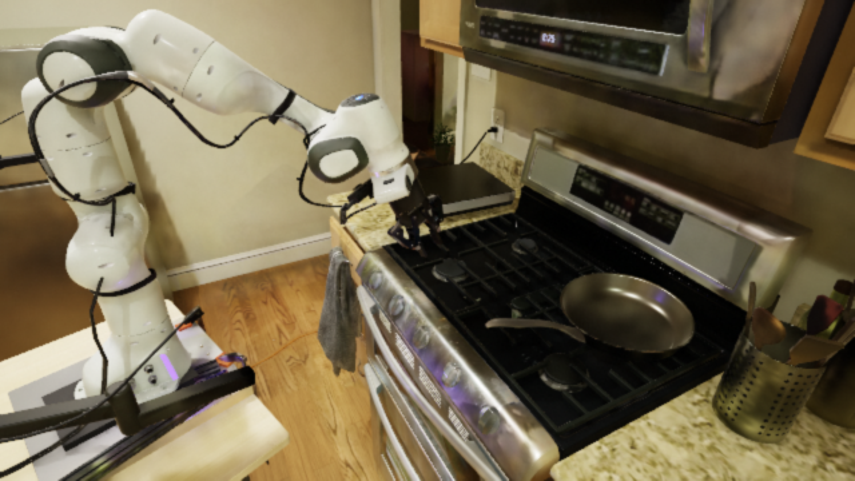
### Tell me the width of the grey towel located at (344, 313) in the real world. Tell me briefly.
5.7 inches, roughly.

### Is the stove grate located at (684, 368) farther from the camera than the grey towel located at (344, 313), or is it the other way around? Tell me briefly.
The grey towel is deeper.

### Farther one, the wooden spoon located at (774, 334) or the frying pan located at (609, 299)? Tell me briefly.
The farther one is the frying pan.

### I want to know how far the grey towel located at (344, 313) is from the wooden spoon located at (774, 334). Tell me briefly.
~46.9 inches

